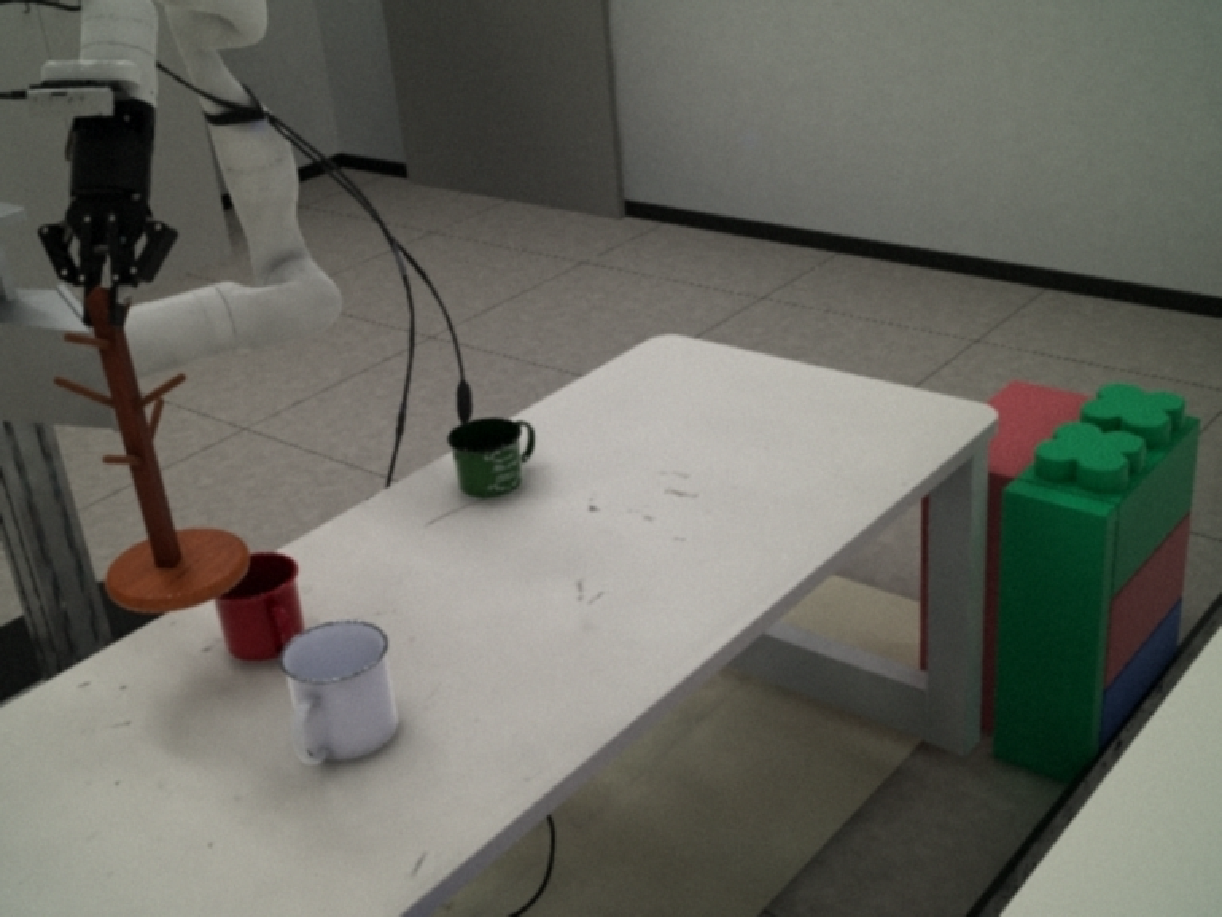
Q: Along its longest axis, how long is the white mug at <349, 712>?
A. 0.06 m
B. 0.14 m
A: B
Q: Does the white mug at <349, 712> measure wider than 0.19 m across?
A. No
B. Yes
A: A
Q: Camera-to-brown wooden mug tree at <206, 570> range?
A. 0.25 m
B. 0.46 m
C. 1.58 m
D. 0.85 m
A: C
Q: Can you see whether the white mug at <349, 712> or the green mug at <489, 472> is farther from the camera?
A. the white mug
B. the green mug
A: B
